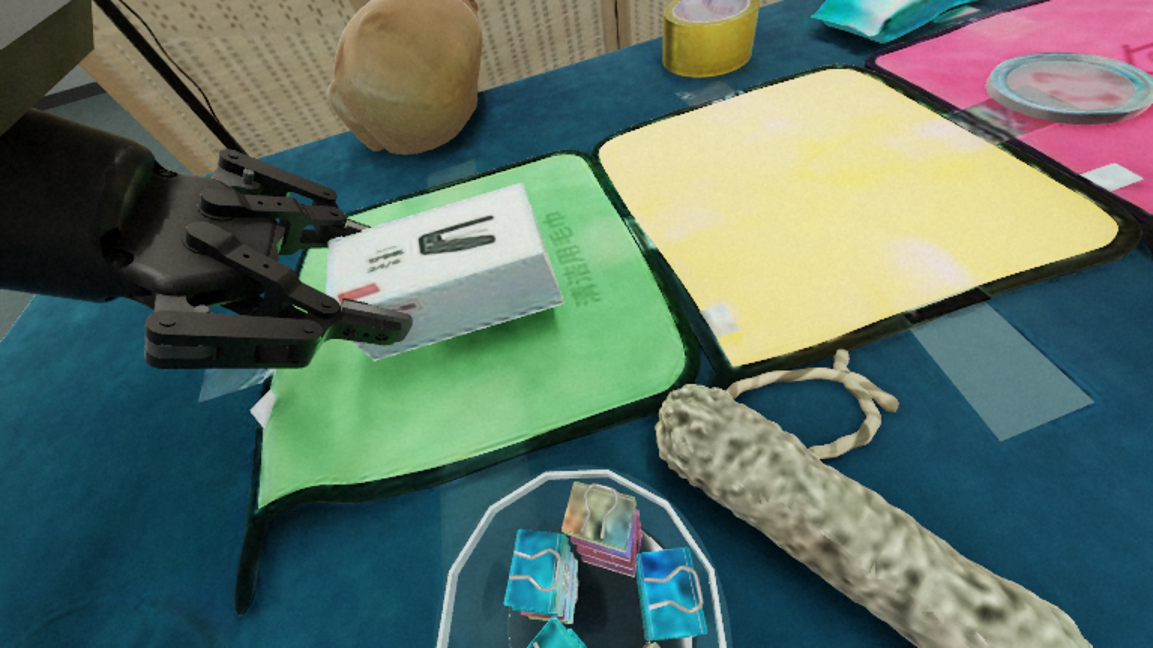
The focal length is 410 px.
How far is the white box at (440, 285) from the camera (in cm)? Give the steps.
Real size ≈ 8.0 cm
Opposite edges: (419, 213), (456, 335)
Size in pixels = sqrt((456 - 419)^2 + (335 - 213)^2) = 127 px
Depth = focal length * real size / size in pixels = 410 * 8.0 / 127 = 25.8 cm
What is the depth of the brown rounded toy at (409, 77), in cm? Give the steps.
Real size ≈ 13.8 cm
Opposite edges: (333, 77), (478, 77)
Size in pixels = 478 - 333 = 145 px
Depth = focal length * real size / size in pixels = 410 * 13.8 / 145 = 39.0 cm
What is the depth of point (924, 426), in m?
0.22
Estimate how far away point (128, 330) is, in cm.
36.7
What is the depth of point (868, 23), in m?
0.43
